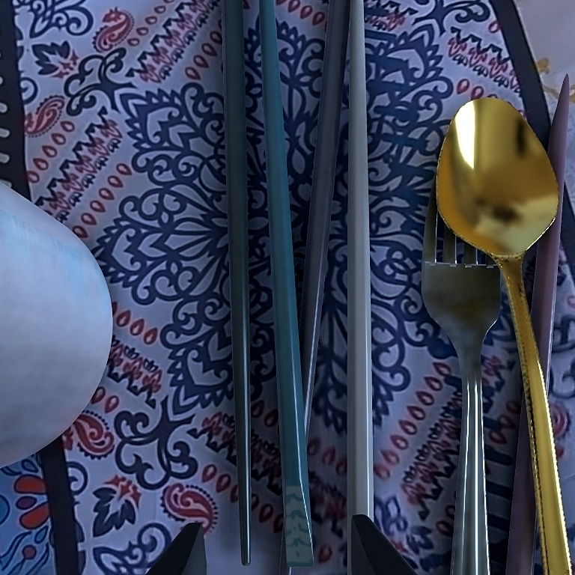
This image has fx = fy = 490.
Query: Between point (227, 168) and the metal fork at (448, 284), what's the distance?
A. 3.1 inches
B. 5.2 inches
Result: A
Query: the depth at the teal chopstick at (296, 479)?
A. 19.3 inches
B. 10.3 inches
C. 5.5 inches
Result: C
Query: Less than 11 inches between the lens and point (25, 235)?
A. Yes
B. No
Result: A
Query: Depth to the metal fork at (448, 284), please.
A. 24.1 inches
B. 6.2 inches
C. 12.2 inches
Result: B
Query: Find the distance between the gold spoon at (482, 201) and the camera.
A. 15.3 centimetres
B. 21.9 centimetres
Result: A
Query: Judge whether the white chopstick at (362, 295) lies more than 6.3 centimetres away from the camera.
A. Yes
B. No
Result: A
